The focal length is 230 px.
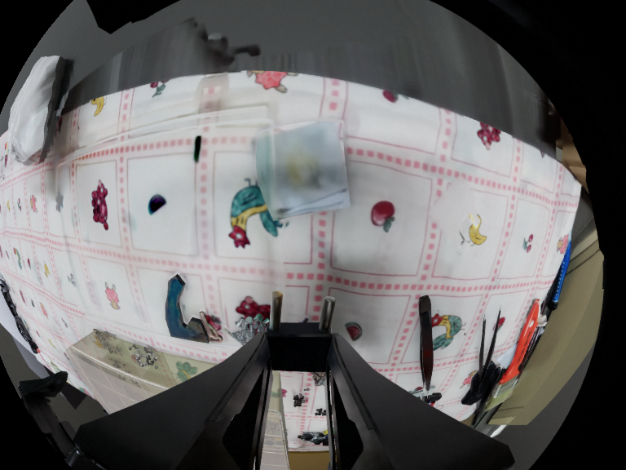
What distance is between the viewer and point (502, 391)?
7.24 inches

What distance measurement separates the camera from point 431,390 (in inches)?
6.92

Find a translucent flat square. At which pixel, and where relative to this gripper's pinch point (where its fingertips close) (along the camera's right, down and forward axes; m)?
[289, 160], offset (-0.006, -0.088, 0.030)

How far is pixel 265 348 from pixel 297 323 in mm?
19

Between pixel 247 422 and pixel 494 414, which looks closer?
pixel 247 422

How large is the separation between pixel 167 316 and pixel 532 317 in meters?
0.343

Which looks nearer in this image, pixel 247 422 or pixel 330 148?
pixel 247 422

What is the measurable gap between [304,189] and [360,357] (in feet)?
0.295

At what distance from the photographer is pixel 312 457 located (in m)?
0.705

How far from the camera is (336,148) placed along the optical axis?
12.0cm

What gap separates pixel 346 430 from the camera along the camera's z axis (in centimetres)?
6.1

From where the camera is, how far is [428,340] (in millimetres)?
152

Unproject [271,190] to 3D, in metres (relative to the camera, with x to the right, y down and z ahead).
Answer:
(-0.023, -0.025, 0.127)

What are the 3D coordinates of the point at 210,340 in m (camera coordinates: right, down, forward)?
(-0.080, 0.082, 0.155)

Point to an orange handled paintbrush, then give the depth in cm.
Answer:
[504,392], 18.6 cm

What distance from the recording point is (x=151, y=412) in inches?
1.07

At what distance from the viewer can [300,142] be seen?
0.390ft

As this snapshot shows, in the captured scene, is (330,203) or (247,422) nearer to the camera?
(247,422)

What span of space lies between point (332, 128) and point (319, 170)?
0.025 meters
